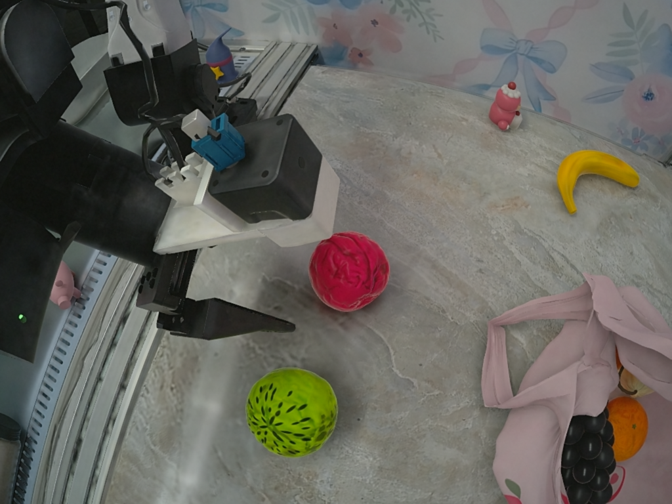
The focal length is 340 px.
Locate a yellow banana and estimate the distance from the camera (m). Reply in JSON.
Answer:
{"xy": [599, 159], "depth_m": 0.355}

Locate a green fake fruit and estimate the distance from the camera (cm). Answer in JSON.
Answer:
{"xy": [283, 420], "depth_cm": 19.8}

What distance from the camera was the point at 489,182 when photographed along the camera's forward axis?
0.369 m

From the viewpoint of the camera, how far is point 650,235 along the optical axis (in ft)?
1.092

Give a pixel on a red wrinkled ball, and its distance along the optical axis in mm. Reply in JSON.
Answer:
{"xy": [348, 263], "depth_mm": 252}

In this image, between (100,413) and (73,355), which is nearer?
(100,413)

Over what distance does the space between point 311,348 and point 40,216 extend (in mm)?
225

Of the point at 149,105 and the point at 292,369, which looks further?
the point at 292,369

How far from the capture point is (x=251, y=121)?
1.345 feet

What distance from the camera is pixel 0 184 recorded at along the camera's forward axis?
0.088 meters

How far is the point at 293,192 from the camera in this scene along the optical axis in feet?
0.367

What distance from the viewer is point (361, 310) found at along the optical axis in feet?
0.982

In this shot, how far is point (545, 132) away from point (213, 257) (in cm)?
47.0

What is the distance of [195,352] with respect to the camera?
281 millimetres

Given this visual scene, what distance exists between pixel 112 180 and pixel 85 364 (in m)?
0.240

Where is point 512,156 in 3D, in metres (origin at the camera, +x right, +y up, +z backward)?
(0.226, 0.122, -0.391)

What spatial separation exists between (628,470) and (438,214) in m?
0.344

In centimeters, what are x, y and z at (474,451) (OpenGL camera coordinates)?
(11.5, -16.5, -23.6)

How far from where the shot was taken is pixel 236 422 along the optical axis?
9.93 inches

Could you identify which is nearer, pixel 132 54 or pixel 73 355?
pixel 132 54
